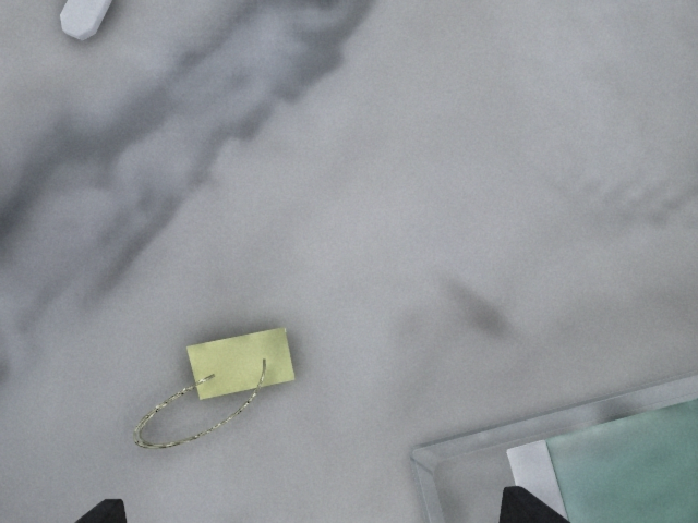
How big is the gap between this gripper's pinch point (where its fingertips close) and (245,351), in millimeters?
114

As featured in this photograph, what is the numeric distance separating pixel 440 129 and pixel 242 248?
0.09m

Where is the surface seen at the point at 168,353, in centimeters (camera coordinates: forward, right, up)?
(21.7, -6.6, -3.4)

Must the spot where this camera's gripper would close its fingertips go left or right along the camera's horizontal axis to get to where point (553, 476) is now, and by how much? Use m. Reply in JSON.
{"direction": "right", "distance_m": 0.064}

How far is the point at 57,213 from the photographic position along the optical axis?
0.22 meters

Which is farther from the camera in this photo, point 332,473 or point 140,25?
point 140,25

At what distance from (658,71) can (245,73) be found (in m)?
0.17

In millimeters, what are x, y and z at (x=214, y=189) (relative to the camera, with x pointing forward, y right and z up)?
(230, -52, 28)

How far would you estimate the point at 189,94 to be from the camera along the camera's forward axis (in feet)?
0.78

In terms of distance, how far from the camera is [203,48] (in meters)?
0.24

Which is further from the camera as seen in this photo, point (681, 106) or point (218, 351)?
point (681, 106)

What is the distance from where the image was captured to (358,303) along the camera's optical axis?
0.739 ft

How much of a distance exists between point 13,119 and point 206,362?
12.3cm

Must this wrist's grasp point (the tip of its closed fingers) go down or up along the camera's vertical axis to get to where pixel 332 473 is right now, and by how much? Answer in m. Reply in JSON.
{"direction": "down", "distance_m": 0.032}

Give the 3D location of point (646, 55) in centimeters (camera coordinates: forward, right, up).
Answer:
(25.4, 12.8, 8.9)

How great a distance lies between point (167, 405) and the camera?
8.41 inches

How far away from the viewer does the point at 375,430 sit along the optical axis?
21.7 cm

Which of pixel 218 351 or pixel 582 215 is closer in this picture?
pixel 218 351

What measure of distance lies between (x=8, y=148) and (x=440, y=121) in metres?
0.17

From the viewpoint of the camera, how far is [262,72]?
0.24 metres

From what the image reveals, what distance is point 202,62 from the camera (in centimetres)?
24.0

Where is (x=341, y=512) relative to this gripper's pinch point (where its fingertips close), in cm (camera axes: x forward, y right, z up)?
(11.0, 0.3, -4.5)

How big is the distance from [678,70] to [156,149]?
0.22 m

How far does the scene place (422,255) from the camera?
23.1 centimetres
